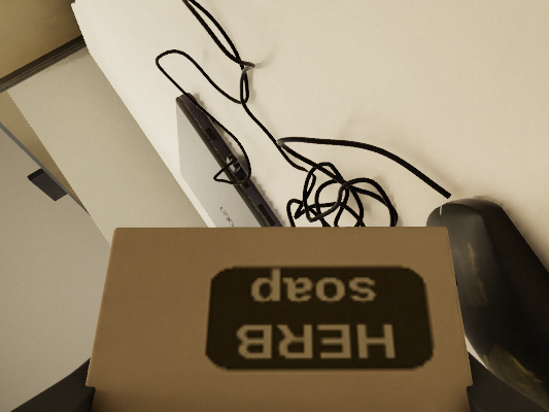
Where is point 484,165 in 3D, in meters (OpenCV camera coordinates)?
(0.085, -0.017, 0.246)

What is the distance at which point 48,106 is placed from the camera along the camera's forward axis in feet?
4.35

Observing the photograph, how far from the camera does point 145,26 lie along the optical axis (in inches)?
26.17

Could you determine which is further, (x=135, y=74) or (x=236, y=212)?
(x=135, y=74)

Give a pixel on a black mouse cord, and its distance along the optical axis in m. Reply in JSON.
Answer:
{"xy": [429, 181], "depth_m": 0.280}

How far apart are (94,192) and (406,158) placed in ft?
3.60

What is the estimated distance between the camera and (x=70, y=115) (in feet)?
4.36

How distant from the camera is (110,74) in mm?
1224

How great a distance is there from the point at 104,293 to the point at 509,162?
0.545ft

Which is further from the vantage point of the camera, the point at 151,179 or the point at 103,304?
the point at 151,179

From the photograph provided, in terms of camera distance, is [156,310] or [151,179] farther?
[151,179]

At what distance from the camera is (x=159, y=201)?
132.2 cm

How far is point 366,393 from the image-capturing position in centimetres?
11.2

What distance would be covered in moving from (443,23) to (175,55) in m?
0.44

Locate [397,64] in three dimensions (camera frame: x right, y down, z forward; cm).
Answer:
(5.2, -6.1, 26.0)

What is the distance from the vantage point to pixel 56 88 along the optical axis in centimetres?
133.5

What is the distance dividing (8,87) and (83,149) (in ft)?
0.68

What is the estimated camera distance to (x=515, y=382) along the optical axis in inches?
10.22
